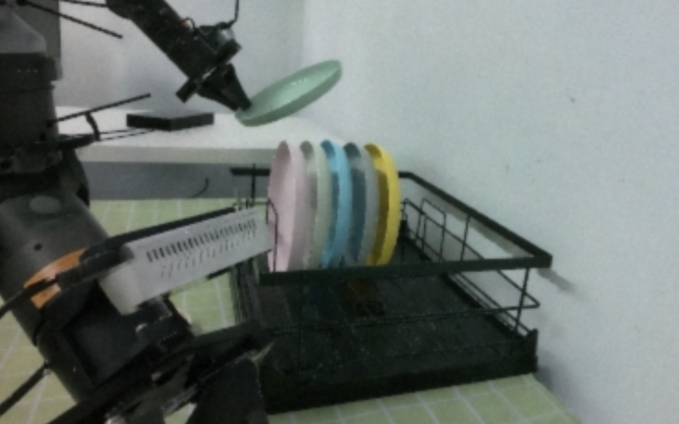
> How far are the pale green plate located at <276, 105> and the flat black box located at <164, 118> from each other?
About 56 cm apart.
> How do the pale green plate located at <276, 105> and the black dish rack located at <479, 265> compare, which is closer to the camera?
The black dish rack, by the look of it.
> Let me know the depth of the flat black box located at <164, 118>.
The depth is 133 cm.
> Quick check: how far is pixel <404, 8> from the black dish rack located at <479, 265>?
Roughly 64 cm.
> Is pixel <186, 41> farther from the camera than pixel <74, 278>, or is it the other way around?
Pixel <186, 41>, I'd say.
